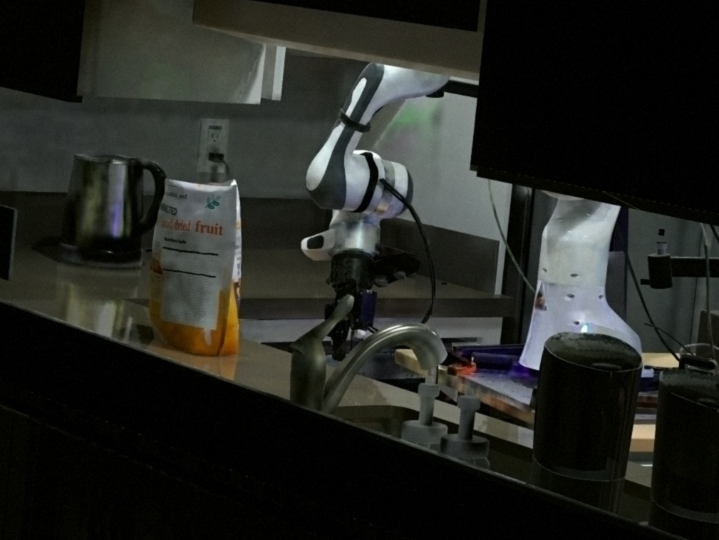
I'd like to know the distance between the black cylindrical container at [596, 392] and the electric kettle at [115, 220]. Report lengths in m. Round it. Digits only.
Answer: 2.4
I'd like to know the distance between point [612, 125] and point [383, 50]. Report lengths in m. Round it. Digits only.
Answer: 0.6
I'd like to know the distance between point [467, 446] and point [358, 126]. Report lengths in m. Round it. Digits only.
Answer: 1.4
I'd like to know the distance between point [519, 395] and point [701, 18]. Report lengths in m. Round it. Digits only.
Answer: 1.6
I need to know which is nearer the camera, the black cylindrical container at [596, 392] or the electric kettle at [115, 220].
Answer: black cylindrical container
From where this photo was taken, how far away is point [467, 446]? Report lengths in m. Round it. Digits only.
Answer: 3.2
